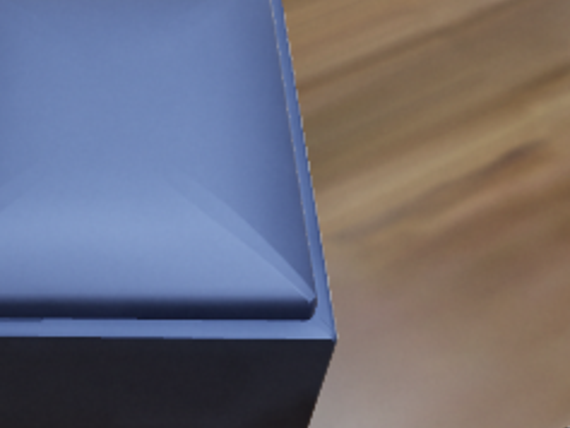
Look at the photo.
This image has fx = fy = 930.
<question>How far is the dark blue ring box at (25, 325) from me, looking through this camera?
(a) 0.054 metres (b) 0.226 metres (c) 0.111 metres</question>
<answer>(c)</answer>
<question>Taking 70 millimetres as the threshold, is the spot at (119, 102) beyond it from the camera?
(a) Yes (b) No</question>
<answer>(a)</answer>
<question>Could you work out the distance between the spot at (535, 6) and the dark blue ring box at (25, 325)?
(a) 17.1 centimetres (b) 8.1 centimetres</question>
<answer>(a)</answer>
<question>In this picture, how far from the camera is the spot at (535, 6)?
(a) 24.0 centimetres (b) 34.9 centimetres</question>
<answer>(a)</answer>
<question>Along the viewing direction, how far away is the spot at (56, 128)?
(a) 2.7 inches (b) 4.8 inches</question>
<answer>(b)</answer>
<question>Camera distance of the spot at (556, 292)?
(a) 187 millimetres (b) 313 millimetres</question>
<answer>(a)</answer>
